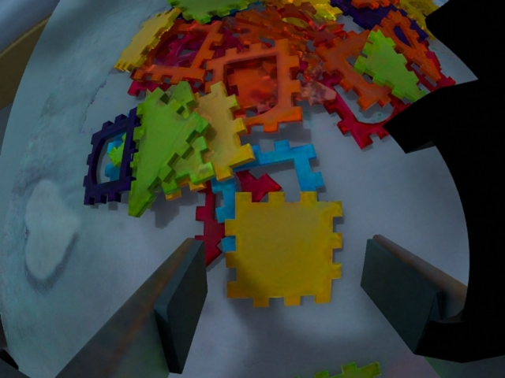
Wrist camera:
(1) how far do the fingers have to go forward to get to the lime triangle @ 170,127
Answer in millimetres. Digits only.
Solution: 28
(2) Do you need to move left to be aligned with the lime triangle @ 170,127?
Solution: yes
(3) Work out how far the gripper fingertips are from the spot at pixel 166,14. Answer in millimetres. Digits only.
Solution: 165
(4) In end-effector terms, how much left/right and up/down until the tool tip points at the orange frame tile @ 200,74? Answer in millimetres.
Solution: 41 left, then 85 up
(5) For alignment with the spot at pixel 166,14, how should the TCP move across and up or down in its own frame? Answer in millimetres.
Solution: 70 left, then 137 up
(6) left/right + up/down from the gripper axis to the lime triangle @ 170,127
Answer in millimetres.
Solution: 51 left, then 54 up
